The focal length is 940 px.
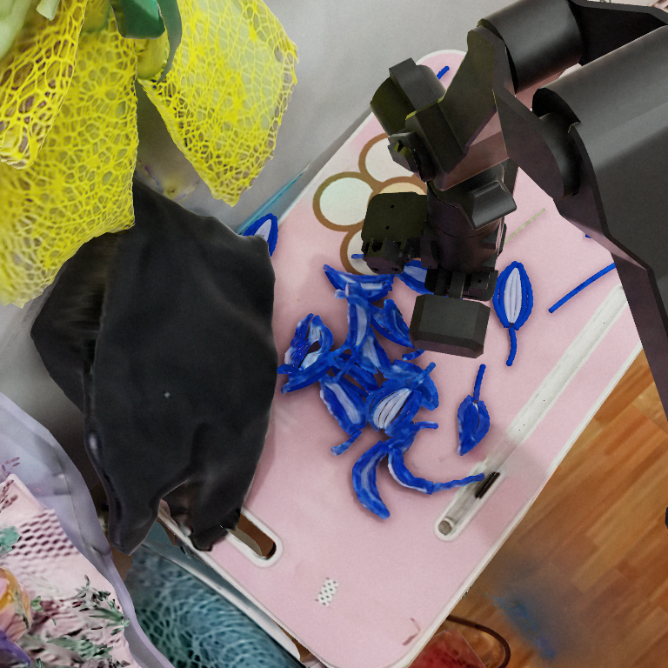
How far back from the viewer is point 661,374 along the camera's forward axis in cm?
44.6

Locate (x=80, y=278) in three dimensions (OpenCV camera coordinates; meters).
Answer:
(-0.226, -0.049, 0.835)

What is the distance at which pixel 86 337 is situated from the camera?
2.582ft

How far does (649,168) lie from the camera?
0.38 m

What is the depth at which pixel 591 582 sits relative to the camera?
107.0 centimetres

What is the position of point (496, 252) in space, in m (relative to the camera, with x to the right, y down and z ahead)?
(0.133, -0.067, 0.767)

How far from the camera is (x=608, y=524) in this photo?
1.09 meters

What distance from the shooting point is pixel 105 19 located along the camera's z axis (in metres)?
0.59

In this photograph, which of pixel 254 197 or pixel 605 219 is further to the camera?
pixel 254 197

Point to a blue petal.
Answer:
(354,408)

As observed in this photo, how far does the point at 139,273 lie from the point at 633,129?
20.35 inches

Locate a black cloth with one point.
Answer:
(132, 344)

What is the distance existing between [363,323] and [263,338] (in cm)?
10.3

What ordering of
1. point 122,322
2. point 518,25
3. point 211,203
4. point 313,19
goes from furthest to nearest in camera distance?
point 211,203
point 313,19
point 122,322
point 518,25

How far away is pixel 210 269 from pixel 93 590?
307 millimetres

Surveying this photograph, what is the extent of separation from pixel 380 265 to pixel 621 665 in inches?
22.38

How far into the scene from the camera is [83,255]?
85.4 centimetres

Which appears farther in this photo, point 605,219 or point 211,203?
point 211,203

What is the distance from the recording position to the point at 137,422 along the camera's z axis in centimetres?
77.5
